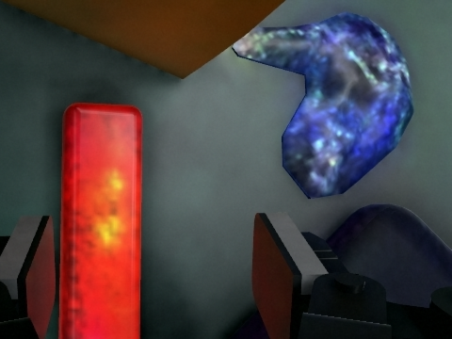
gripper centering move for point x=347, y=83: right 67 millimeters and up 29 millimeters
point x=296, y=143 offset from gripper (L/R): right 50 millimeters
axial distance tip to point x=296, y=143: 72 millimeters
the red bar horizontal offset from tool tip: left 14 millimeters
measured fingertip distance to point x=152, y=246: 62 millimeters
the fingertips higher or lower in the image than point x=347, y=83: lower
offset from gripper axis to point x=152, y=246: right 1 millimeter and down 21 millimeters
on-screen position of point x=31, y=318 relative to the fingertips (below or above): below
